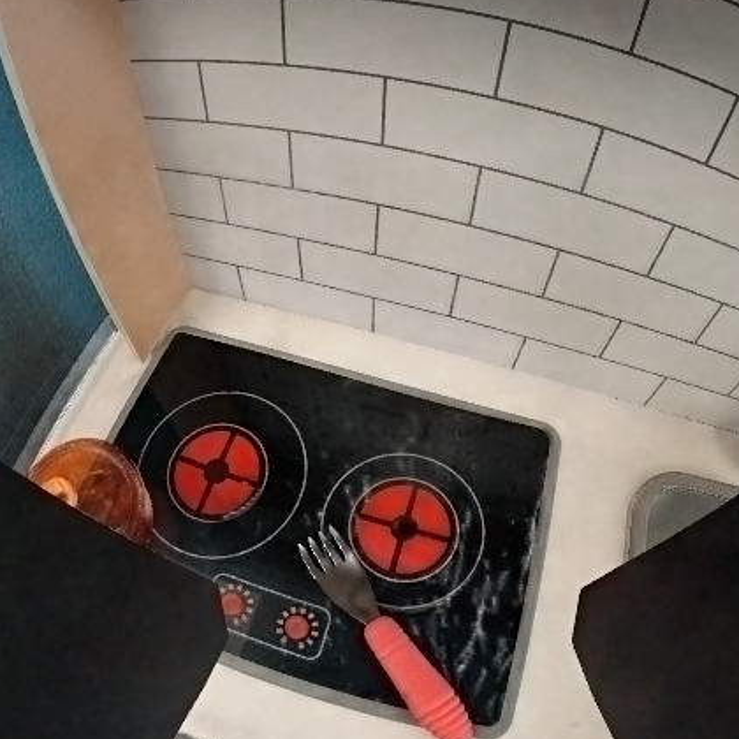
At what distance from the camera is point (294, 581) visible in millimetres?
260

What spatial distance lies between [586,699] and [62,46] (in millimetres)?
420

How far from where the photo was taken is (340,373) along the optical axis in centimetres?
33.5

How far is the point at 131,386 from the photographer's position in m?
0.333

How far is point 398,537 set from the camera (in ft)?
0.901

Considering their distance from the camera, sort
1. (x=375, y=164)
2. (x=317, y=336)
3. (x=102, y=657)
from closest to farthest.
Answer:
(x=102, y=657) < (x=375, y=164) < (x=317, y=336)

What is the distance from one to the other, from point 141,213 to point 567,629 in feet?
1.144

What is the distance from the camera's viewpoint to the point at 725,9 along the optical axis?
0.422 feet

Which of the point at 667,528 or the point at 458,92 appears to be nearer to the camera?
the point at 458,92

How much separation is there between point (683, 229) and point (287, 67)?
0.675ft

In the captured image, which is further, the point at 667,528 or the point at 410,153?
the point at 667,528

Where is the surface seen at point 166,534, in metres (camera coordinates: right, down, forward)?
(-0.118, 0.092, 0.272)

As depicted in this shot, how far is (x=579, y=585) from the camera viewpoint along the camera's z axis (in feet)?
0.853

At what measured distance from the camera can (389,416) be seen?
31.8 centimetres

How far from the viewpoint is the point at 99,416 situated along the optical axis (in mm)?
319

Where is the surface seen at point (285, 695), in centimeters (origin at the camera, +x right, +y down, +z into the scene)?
(-4.6, 16.6, 22.8)

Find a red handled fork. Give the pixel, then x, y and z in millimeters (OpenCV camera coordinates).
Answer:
(347, 581), at (-13, 111, 259)

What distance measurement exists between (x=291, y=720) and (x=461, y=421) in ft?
0.659
